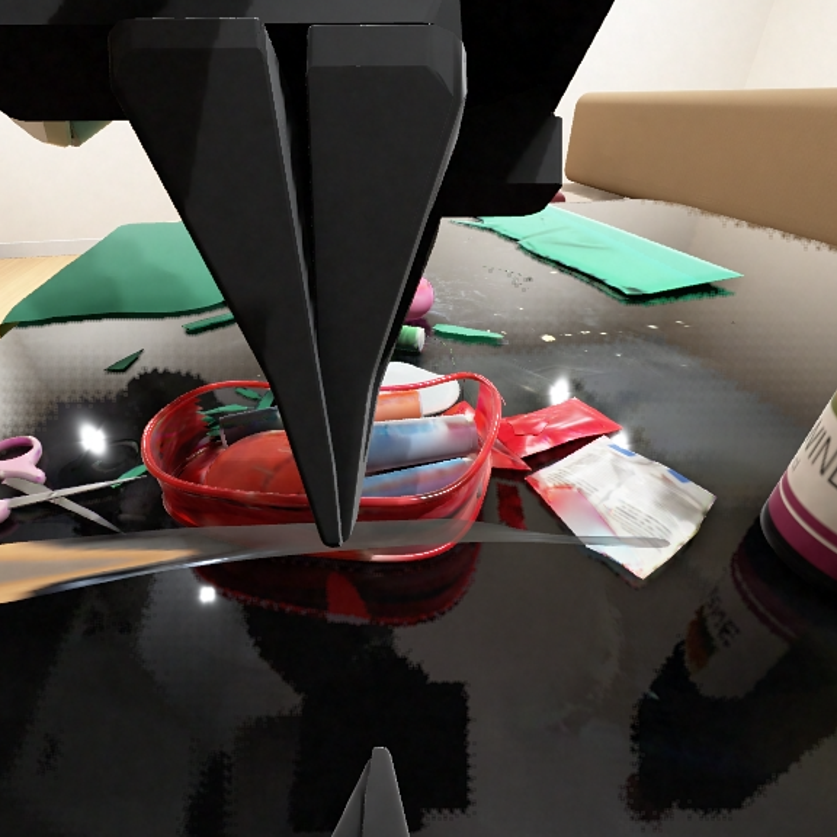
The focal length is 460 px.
The off-center distance of the pink handled scissors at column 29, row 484 from the gripper centerline is 17.5 cm left.
In the gripper's forward direction, the gap from the tips to the pink handled scissors measures 12.6 cm.
Considering the spot at column 525, row 797 and the white thread spool seen at column 393, row 445, the one nearest the gripper tips turns out to be the spot at column 525, row 797.
The Euclidean distance from the gripper fingertips to the spot at column 792, row 449 is 26.7 cm.
Pointing the TCP at the pink handled scissors means moving it in the image up.
